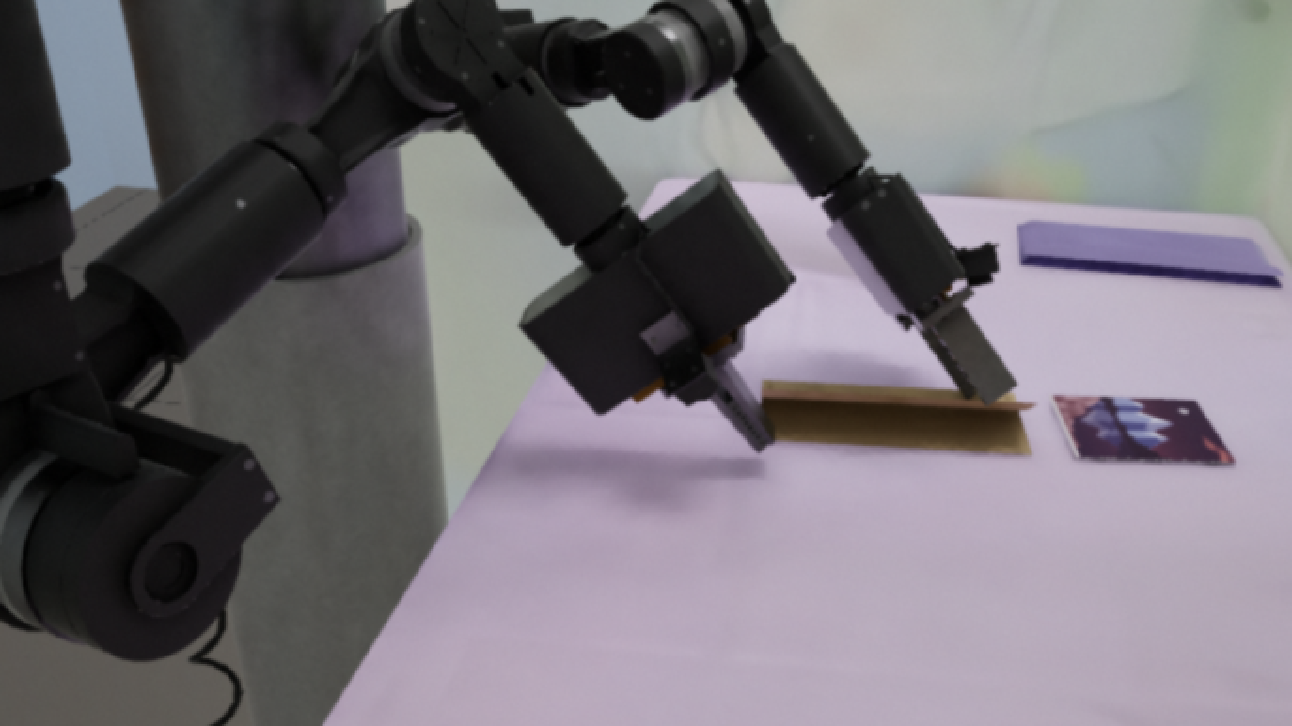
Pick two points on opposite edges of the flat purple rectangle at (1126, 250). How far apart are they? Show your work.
True span ≈ 21.4 cm
Edges: (1019, 241), (1269, 263)
Span in the image = sqrt((1269 - 1019)^2 + (263 - 241)^2) = 251 px
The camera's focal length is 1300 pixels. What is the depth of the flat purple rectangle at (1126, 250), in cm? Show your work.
Distance from the camera = focal length * true span / span in the image = 1300 * 21.4 / 251 = 110.8 cm
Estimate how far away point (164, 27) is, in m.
0.759
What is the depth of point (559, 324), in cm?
75.9
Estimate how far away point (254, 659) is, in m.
1.010
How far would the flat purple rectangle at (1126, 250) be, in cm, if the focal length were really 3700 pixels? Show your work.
Distance from the camera = focal length * true span / span in the image = 3700 * 21.4 / 251 = 315.5 cm
